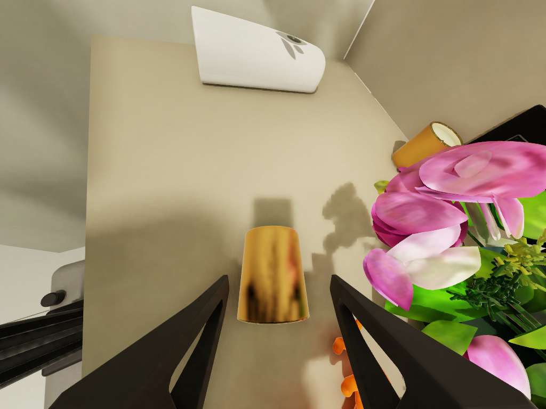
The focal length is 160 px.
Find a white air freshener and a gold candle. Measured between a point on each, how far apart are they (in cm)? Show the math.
White air freshener: at (229, 47), depth ≈ 20.9 cm
Gold candle: at (267, 252), depth ≈ 11.5 cm
Offset across the image ≈ 24.4 cm
Depth offset = 20.9 - 11.5 = 9.4 cm
Total distance = √(offset across the image² + depth offset²) = √(24.4² + 9.4²) = 26.1 cm
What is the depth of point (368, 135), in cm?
28.4
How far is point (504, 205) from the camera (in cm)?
6.0
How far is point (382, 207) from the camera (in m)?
0.092
